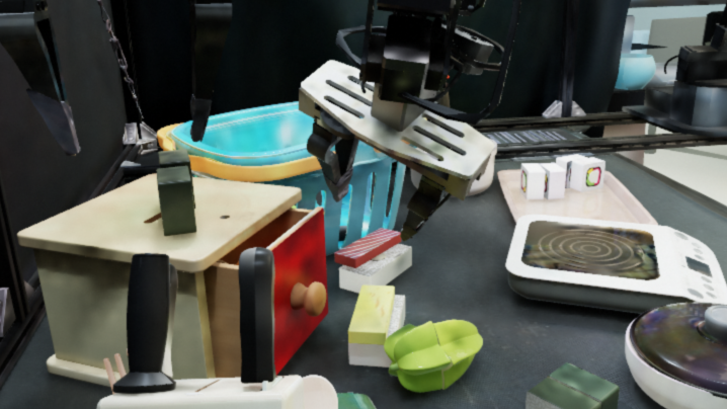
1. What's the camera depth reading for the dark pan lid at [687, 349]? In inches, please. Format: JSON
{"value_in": 16.7}
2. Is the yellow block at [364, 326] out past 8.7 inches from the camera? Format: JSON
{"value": true}
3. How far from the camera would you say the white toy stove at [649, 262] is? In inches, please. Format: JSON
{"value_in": 22.3}
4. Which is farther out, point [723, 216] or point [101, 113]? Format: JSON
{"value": "point [101, 113]"}
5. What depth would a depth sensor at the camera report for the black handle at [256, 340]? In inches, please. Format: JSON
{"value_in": 9.9}
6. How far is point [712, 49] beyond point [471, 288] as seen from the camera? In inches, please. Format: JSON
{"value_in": 17.5}
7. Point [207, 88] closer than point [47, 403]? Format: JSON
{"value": true}
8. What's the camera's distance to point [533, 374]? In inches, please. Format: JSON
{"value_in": 18.7}
